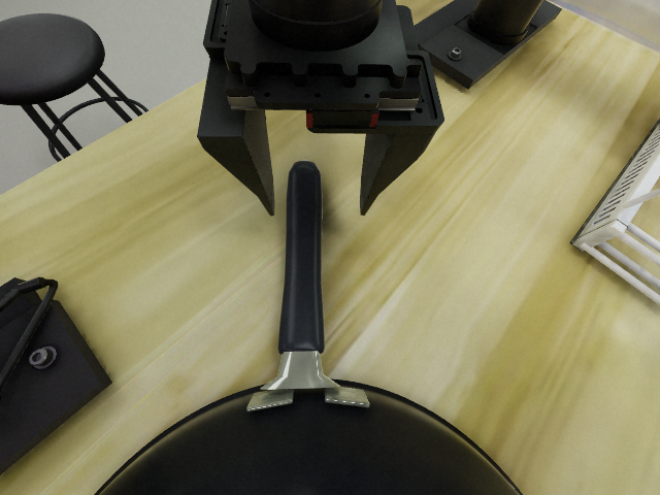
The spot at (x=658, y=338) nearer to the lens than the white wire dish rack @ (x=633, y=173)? Yes.
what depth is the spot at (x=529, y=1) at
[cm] 29.0 cm.
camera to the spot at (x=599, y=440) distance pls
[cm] 18.8 cm.
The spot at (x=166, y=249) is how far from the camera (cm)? 22.4 cm.
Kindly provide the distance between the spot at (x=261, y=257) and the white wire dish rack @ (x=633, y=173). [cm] 34.3 cm.
